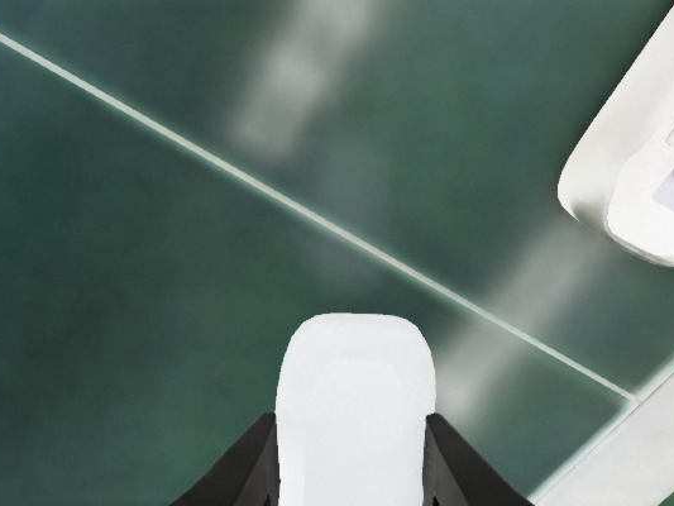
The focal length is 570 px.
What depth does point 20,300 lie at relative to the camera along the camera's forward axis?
0.592ft

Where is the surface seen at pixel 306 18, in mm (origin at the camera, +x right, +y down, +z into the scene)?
(-8, -60, 146)

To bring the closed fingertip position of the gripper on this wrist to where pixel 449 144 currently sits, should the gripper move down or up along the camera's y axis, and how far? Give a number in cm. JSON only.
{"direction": "up", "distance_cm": 6.6}

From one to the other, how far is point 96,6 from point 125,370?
0.112 m

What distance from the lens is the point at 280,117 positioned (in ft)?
0.513

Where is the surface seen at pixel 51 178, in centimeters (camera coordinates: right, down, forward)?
(-8.2, -2.1, 16.4)

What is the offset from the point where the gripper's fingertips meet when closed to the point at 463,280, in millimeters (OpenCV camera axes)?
(36, -27, 66)

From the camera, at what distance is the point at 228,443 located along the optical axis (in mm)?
205

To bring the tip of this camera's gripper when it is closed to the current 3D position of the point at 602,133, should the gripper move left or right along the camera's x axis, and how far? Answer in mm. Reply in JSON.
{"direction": "right", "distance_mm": 66}

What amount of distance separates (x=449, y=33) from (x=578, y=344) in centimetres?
10.7

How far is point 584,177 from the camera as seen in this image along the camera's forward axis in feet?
0.496

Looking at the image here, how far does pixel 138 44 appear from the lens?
0.488 ft

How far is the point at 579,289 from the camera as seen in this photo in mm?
179

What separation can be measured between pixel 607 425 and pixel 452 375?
5.9cm

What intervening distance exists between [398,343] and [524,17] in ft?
0.316

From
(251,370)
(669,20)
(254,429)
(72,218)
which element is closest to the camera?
(254,429)

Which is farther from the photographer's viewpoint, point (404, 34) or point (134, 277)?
point (134, 277)

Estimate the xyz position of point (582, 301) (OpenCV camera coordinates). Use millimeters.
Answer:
(76, 15, 181)

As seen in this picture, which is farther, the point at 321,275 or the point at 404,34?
the point at 321,275

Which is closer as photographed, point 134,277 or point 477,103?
point 477,103

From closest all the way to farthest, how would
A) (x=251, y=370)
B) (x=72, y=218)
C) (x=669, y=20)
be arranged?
(x=669, y=20), (x=72, y=218), (x=251, y=370)

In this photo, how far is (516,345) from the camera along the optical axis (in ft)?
0.615

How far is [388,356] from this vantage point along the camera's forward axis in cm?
9.9

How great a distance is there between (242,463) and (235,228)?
0.096 m

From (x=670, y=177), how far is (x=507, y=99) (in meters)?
0.045

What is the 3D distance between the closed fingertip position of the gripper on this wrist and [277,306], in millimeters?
76

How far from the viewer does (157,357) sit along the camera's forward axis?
0.621 ft
